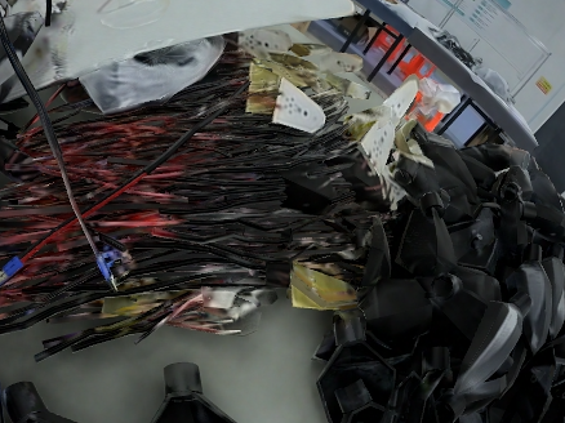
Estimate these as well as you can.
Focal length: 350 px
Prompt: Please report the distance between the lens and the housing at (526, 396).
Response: 7.4 inches

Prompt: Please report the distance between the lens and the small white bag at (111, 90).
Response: 6.3 inches

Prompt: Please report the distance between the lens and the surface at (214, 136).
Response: 8.5 inches

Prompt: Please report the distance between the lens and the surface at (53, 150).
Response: 4.6 inches

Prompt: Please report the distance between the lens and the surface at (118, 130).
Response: 7.4 inches

